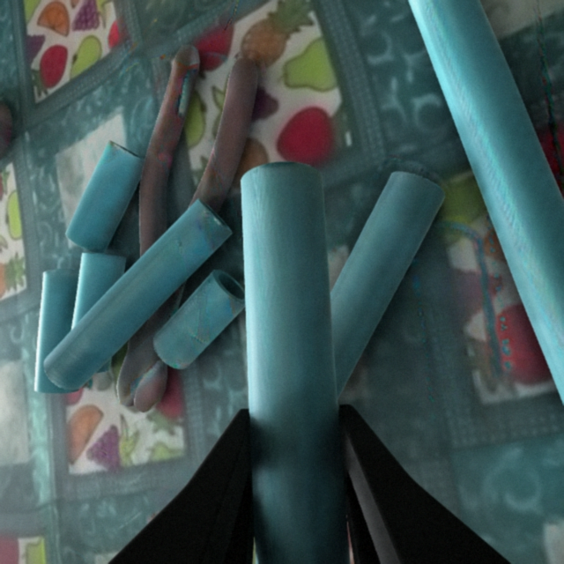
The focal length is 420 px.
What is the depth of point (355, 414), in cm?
9.5
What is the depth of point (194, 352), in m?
0.186
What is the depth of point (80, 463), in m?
0.228
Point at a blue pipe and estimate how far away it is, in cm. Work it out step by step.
Position in the image: (277, 370)
Edges: (247, 366), (334, 361)
Span in the image = √((334 - 247)² + (366 - 361)²) = 87 px
Physical span ≈ 2.0 cm
Distance from the camera = focal length · physical span / span in the image = 420 · 2.0 / 87 = 9.7 cm
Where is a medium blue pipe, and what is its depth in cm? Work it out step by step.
Position in the image: (418, 199)
Edges: (342, 268), (393, 294)
Span in the image = √((393 - 342)² + (294 - 268)²) = 57 px
Physical span ≈ 2.1 cm
Distance from the camera = focal length · physical span / span in the image = 420 · 2.1 / 57 = 15.5 cm
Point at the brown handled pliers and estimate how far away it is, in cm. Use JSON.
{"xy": [162, 141], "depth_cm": 21.1}
